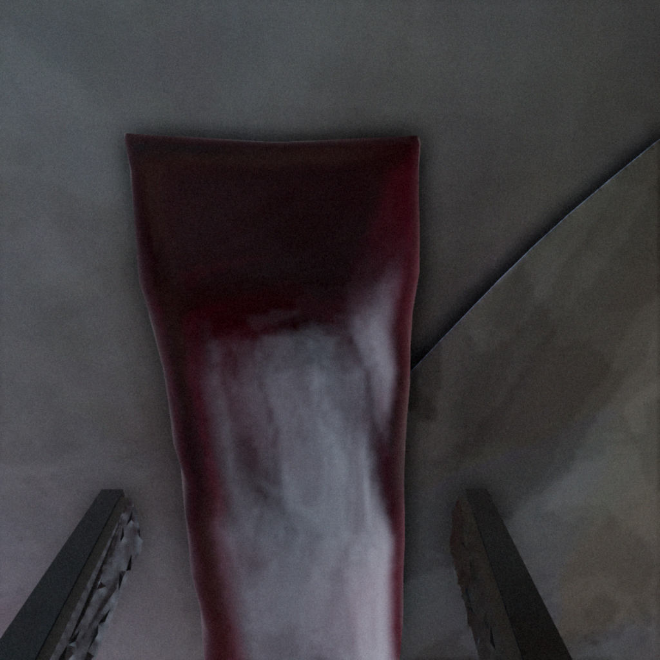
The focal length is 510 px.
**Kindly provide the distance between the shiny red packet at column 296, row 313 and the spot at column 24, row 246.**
They're about 6.3 centimetres apart.

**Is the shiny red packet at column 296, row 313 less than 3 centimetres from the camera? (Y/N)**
N

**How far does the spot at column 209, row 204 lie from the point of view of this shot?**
The depth is 7.1 centimetres.

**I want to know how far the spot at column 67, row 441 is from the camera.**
I'd estimate 12.2 centimetres.

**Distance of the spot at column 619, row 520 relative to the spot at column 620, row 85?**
Somewhere around 10.0 centimetres.

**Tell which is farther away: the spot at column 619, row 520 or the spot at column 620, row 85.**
The spot at column 619, row 520 is the more distant one.

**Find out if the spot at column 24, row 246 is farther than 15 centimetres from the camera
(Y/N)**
N

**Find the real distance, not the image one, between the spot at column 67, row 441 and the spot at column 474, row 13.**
Close to 12.2 centimetres.

